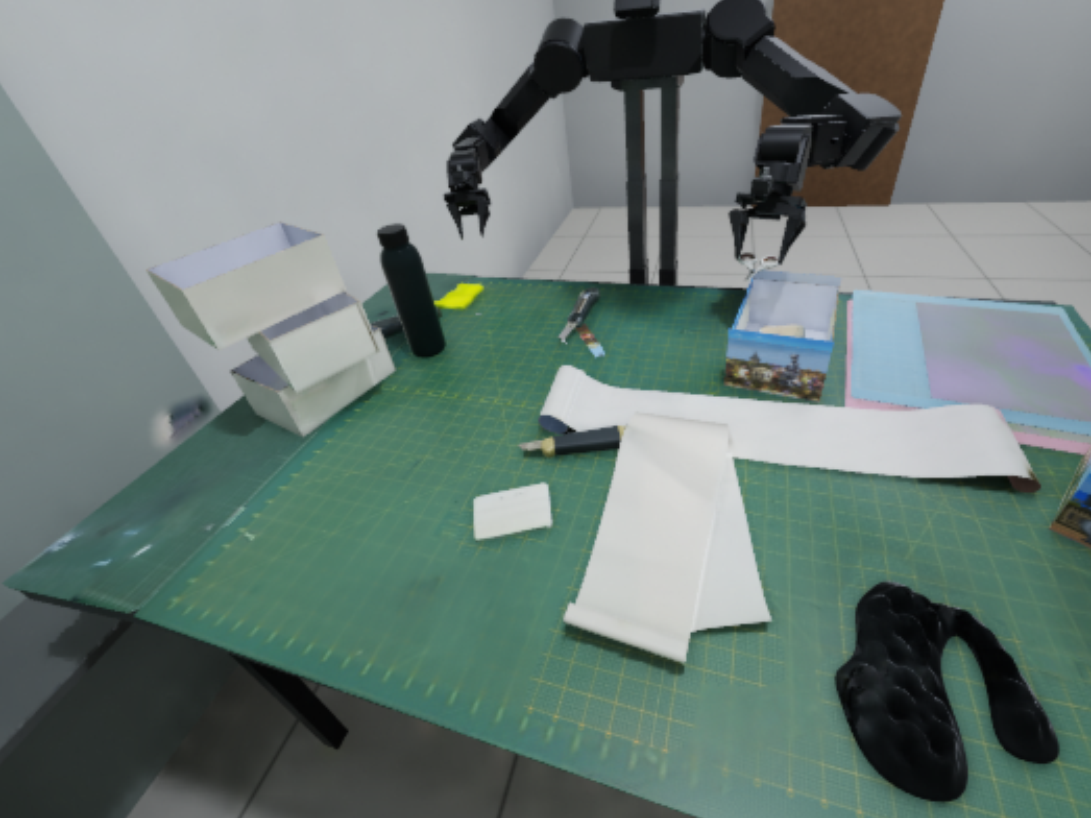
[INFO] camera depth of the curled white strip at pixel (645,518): 64 cm
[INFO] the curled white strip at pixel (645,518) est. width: 13 cm
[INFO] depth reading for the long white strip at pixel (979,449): 65 cm
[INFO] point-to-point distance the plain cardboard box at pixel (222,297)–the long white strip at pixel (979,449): 101 cm
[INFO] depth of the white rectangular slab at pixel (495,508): 68 cm
